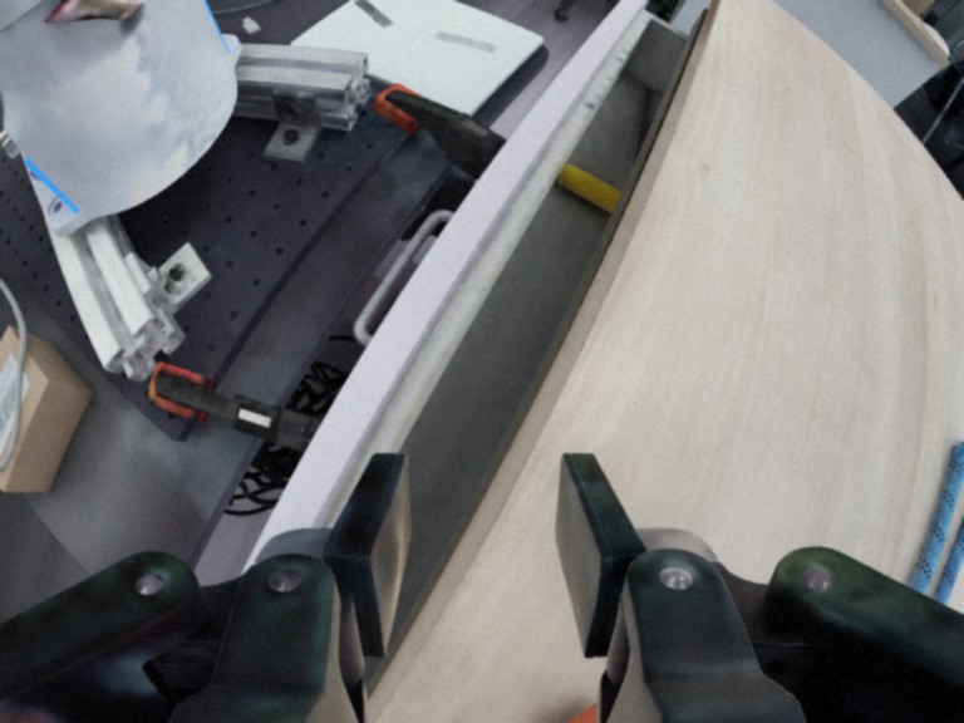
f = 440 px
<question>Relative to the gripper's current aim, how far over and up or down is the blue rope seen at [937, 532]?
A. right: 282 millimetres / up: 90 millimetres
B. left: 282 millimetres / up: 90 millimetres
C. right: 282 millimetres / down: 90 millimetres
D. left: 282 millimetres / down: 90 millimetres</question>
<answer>C</answer>
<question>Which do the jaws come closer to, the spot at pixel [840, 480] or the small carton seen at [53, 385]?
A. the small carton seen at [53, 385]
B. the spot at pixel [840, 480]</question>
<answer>B</answer>
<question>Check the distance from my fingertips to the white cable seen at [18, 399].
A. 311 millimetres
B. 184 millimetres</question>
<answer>A</answer>
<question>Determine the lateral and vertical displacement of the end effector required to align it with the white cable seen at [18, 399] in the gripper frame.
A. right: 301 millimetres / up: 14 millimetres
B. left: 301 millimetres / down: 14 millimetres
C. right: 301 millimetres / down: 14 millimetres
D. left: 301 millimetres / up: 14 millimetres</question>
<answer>B</answer>
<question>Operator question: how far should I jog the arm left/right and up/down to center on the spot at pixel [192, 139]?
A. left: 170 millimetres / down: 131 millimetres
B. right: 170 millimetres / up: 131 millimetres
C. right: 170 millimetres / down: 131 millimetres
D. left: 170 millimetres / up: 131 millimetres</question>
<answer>D</answer>
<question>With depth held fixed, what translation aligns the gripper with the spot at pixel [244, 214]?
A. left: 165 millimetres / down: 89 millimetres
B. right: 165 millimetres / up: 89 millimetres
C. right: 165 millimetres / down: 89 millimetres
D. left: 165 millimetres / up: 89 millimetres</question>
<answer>D</answer>
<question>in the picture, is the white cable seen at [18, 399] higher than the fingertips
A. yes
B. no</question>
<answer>A</answer>
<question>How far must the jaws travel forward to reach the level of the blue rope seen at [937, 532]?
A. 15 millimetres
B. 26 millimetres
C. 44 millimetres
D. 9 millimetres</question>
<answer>C</answer>
